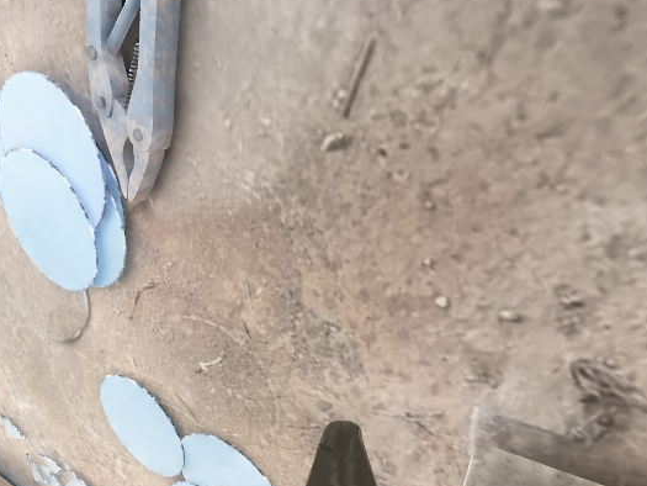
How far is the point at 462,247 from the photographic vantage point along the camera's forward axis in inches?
6.31

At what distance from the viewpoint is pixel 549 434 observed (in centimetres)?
16.9

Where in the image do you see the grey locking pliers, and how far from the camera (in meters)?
(132, 119), 0.214 meters

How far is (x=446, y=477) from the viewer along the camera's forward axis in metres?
0.209

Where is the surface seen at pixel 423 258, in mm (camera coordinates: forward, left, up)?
(171, -48, -7)

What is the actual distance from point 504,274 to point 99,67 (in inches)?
9.55

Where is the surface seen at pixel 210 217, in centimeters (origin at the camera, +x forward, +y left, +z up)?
(23.2, 7.0, 1.6)

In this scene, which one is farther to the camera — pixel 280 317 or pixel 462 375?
pixel 280 317

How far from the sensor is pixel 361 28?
0.151 metres

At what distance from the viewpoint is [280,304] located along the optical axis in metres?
0.228

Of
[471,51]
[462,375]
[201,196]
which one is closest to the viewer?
[471,51]

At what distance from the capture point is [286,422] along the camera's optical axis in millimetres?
264

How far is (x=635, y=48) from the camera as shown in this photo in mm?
111

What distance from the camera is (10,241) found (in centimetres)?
37.5

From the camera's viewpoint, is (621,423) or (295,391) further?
(295,391)

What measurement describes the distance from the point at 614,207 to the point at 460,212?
56 mm

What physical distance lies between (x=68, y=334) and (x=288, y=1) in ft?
1.251

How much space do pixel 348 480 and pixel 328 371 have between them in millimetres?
162
